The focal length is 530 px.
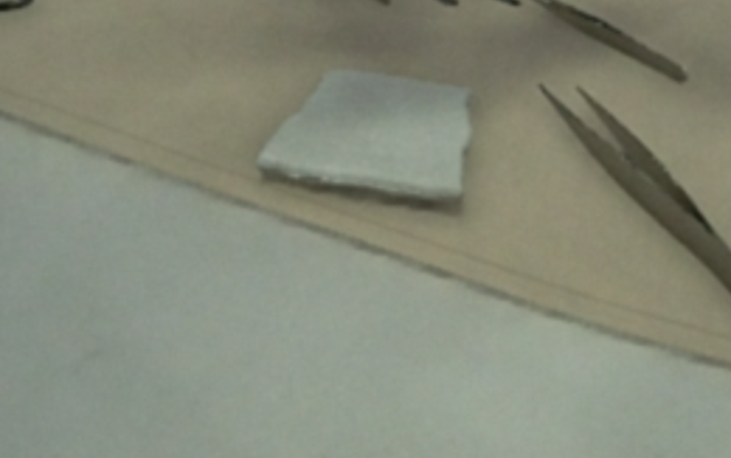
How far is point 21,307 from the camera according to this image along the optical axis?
11.8cm

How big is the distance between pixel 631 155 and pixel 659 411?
99 mm

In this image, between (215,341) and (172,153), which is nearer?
(215,341)

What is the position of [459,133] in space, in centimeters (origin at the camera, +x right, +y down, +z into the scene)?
(3.2, -3.1, 16.2)

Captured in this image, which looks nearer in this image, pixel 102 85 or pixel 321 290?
pixel 321 290

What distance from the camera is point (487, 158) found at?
16.5 centimetres

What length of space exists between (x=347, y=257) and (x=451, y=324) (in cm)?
3.1

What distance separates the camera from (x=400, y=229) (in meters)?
0.14

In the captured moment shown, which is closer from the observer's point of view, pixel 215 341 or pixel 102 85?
pixel 215 341

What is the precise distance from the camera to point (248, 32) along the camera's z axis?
233 millimetres

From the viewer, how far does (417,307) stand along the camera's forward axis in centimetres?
11.9

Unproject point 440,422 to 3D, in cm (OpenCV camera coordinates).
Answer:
(1.5, 3.4, 9.8)

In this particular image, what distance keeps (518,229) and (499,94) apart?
8.9 centimetres

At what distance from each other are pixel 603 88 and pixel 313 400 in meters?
0.19

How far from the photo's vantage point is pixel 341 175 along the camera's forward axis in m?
0.14

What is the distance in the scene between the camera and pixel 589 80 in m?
0.23

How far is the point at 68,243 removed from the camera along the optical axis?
13.2cm

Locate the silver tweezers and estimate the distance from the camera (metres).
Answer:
[687,231], 0.132 metres
